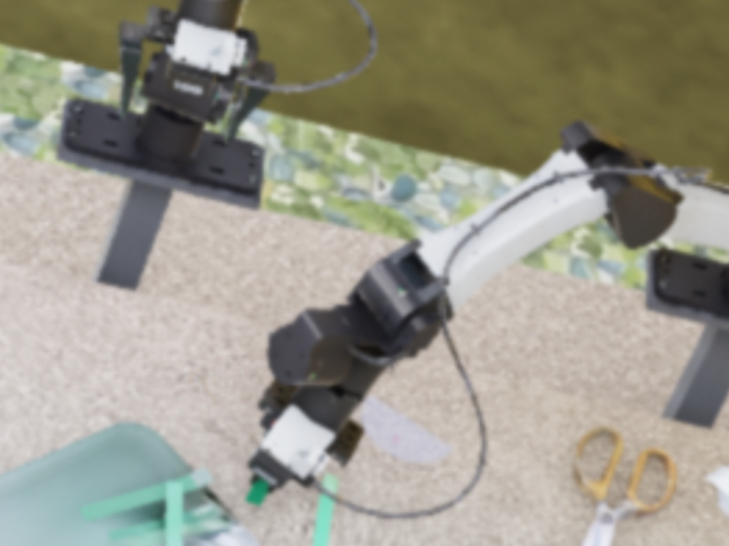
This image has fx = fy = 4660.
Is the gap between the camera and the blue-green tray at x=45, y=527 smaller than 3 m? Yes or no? no
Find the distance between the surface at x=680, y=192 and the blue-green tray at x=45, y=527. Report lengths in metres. As the crow flies, the surface at x=680, y=192 to the blue-green tray at x=45, y=527 is 0.69 m.
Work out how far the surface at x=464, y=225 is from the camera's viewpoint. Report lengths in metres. The camera sees the surface at x=464, y=225 at a depth of 4.39 m.
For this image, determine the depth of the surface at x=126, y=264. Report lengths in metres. The camera sees the surface at x=126, y=264 at a depth of 4.76 m.
